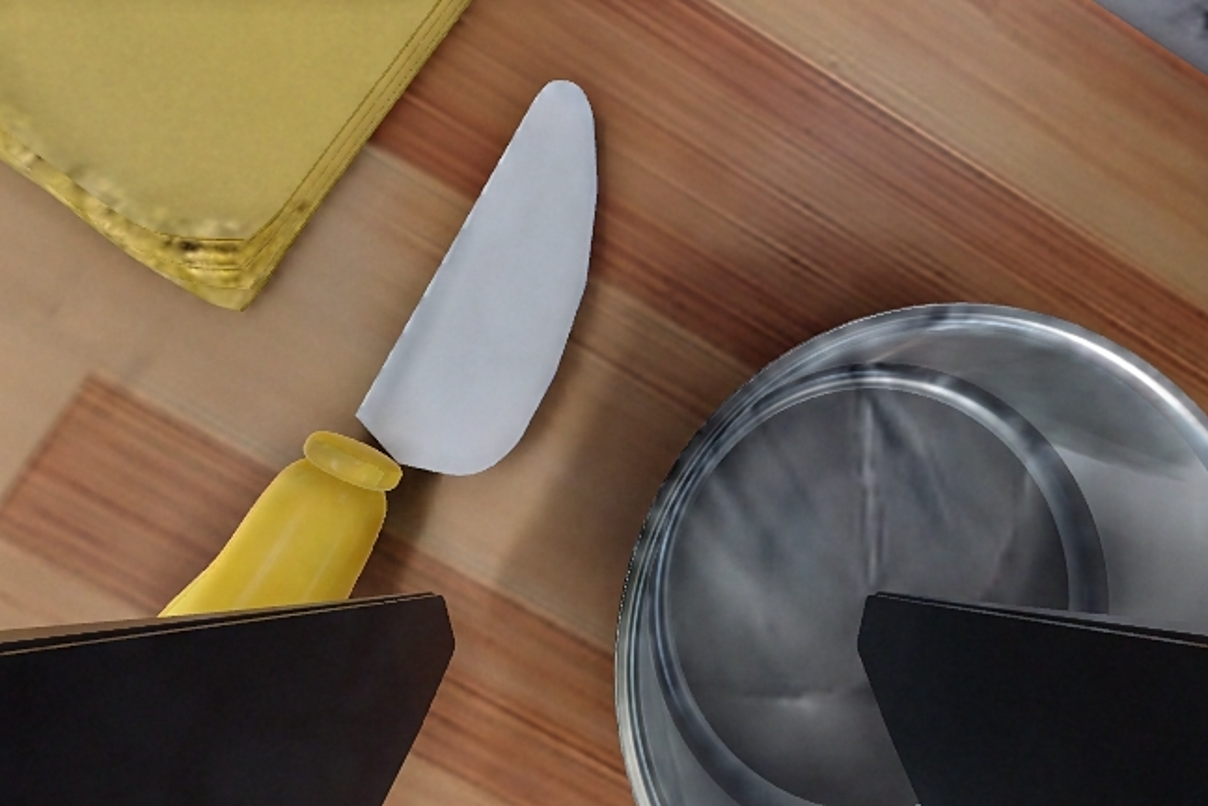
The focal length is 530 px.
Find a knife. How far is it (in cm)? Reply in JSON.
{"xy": [541, 193], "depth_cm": 9.6}
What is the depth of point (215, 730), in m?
0.042
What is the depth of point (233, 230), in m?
0.091
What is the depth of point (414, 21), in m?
0.096
